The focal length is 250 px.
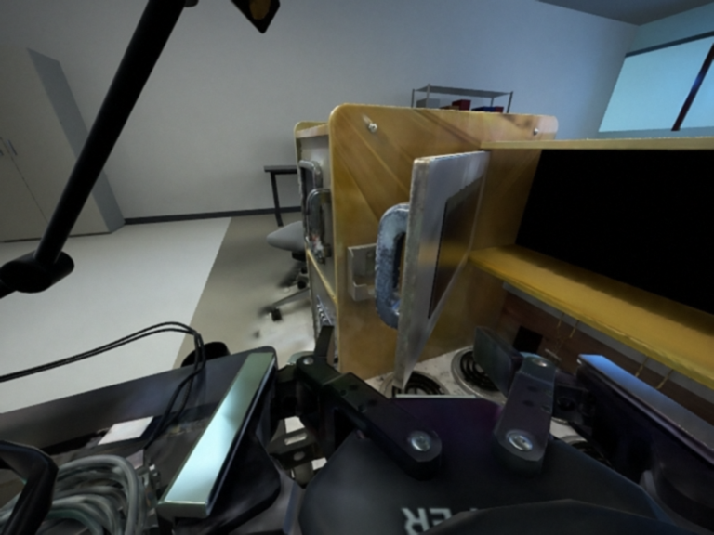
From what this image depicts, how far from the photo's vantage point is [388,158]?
0.33 m

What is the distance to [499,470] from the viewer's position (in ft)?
0.20

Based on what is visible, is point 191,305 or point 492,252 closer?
point 492,252

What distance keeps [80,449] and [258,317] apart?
1.39 meters

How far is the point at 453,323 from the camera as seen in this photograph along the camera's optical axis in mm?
518

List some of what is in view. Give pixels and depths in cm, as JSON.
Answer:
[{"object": "coiled cable", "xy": [105, 515], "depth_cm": 15.6}, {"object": "microwave door", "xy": [435, 269], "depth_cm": 20.4}]

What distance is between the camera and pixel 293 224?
1607 mm

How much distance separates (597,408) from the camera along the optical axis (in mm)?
93

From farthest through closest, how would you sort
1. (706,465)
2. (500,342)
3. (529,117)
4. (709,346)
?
(529,117), (709,346), (500,342), (706,465)

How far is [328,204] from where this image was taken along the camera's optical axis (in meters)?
0.37

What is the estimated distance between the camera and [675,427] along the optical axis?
2.77 inches

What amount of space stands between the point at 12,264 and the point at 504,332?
0.77m

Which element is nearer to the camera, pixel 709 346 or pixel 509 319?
pixel 709 346

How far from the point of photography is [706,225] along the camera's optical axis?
273mm

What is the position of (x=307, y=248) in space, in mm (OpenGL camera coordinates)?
(-124, 48, -622)

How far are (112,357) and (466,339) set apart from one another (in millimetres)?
1696

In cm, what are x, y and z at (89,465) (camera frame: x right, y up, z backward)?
(-18.2, -13.5, -17.0)

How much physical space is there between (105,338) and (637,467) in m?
2.04
